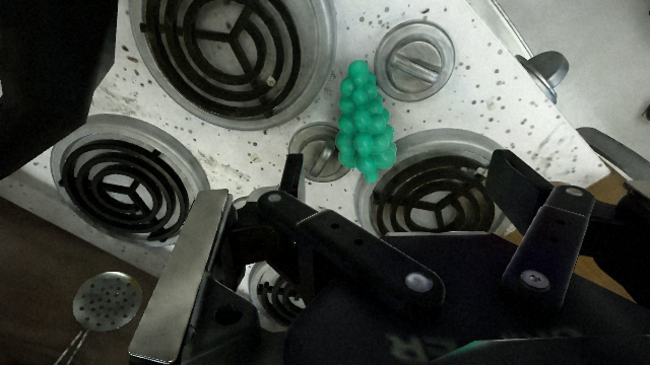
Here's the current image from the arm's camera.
The object referred to as the teal toy is roughly 9 centimetres long.
The estimated width of the teal toy is 4 centimetres.
The segment joining the hob knob at column 420, row 57 and the oven knob at column 547, row 63 has a length of 13 centimetres.
From the image, the width of the hob knob at column 420, row 57 is estimated at 3 centimetres.
